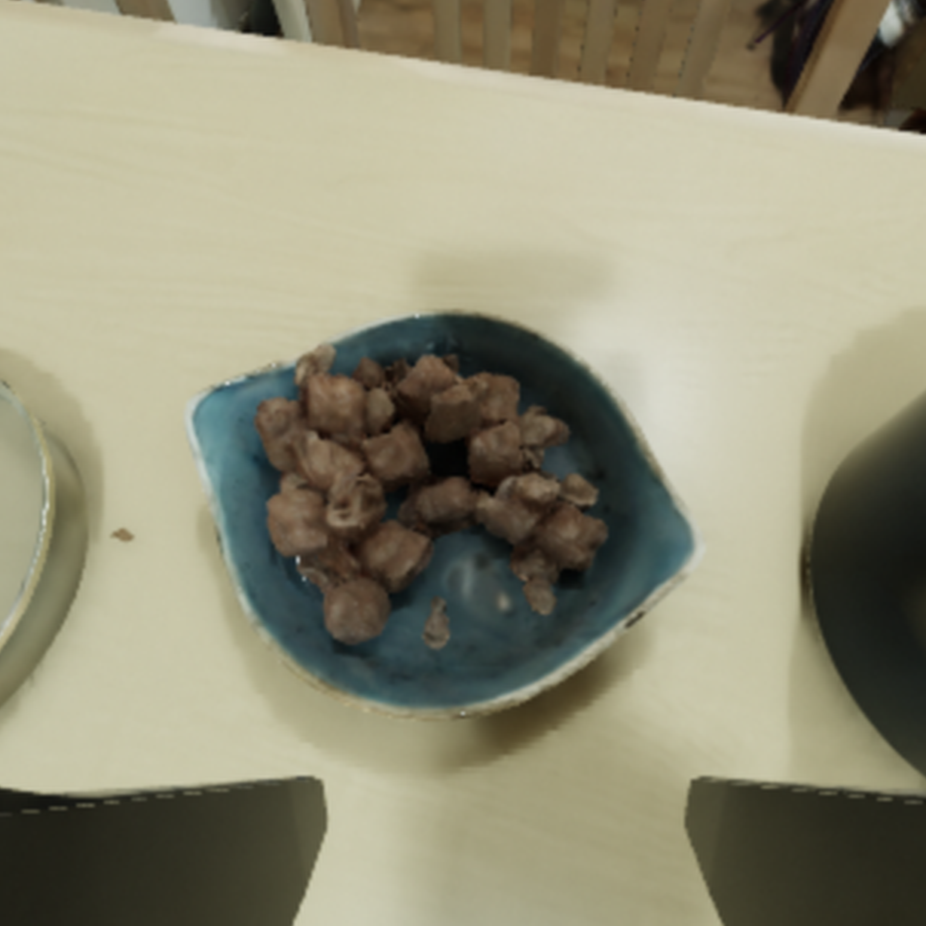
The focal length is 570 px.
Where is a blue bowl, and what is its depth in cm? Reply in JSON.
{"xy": [514, 649], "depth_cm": 24.4}
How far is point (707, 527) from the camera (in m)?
0.27
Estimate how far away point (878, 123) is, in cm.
142.6
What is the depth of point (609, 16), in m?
0.49
